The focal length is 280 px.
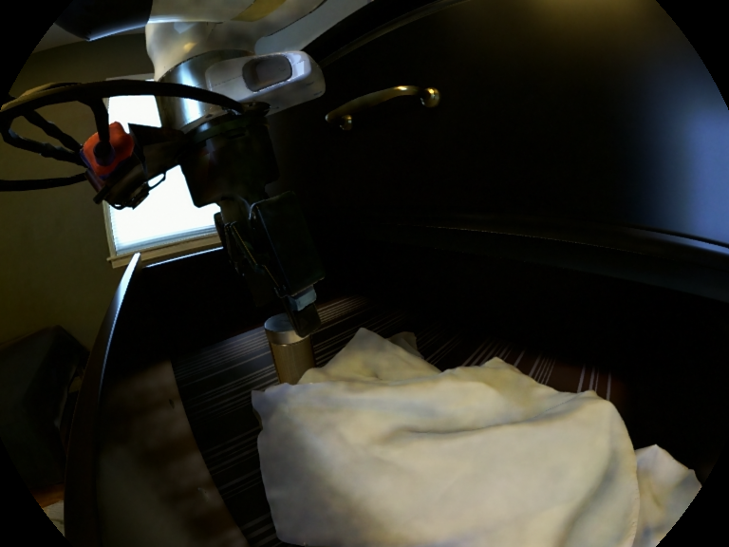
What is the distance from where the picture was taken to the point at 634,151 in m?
0.088

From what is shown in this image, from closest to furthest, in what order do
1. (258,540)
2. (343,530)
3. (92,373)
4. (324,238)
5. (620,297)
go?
1. (92,373)
2. (343,530)
3. (258,540)
4. (620,297)
5. (324,238)

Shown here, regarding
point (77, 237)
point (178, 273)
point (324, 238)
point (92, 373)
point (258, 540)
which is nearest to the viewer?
point (92, 373)

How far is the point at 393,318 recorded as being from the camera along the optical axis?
447 mm

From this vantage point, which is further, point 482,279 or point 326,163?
point 482,279

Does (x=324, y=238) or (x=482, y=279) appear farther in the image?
(x=324, y=238)

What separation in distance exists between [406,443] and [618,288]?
0.943ft

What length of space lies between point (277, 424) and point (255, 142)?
0.661 feet

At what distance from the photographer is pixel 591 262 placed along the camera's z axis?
135 mm

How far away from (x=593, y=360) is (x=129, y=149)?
0.460 m

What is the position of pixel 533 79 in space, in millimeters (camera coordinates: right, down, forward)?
(105, -120, 117)

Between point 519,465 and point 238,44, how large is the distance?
0.297 meters

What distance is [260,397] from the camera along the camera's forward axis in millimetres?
201

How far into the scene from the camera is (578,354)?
0.267 metres

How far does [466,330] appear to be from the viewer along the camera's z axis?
15.27 inches

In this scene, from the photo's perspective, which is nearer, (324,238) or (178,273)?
(178,273)

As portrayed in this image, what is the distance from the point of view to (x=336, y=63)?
231mm

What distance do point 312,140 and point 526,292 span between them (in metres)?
0.321

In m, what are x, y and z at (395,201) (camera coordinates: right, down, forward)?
(0.026, -0.060, 0.225)

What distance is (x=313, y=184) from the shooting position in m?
0.303

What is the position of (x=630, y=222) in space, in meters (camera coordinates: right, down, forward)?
(0.148, -0.028, 0.100)

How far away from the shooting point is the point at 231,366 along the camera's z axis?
1.078 feet

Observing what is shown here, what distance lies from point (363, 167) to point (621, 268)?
224mm
